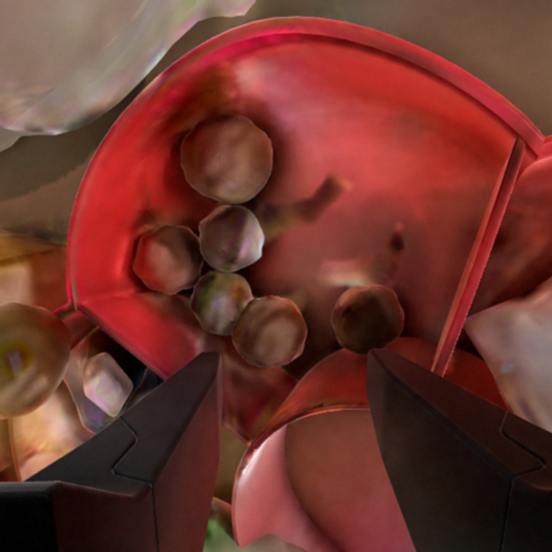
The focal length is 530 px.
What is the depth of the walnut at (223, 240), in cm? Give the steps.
Actual size ≈ 2.2 cm
Edge pixels: (200, 251), (259, 224)
Size in pixels = √((259 − 200)² + (251 − 224)²) = 65 px
Depth = focal length × actual size ÷ size in pixels = 530 × 2.2 ÷ 65 = 17.9 cm
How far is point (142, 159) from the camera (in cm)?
16.9
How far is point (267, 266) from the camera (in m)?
0.19
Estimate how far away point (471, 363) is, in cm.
16.2
